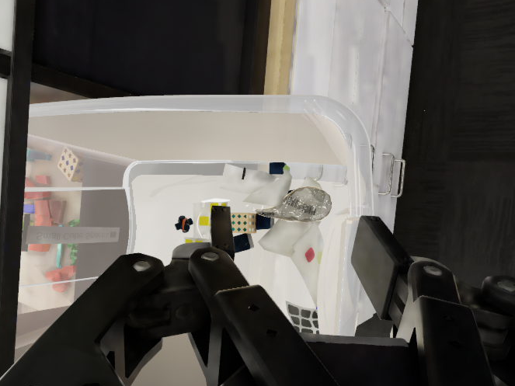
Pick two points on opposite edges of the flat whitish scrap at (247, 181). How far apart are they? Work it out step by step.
Actual size ≈ 3.6 cm
Edges: (245, 193), (250, 169)
Size in pixels = √((250 − 245)² + (193 − 169)²) = 25 px
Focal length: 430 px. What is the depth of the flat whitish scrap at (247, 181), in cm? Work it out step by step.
Distance = focal length × actual size / size in pixels = 430 × 3.6 / 25 = 61.9 cm
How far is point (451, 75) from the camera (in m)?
1.268
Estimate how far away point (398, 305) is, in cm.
13.1
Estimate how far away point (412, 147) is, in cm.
133.3
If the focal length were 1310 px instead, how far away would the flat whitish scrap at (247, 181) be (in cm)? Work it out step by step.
Distance = focal length × actual size / size in pixels = 1310 × 3.6 / 25 = 188.6 cm
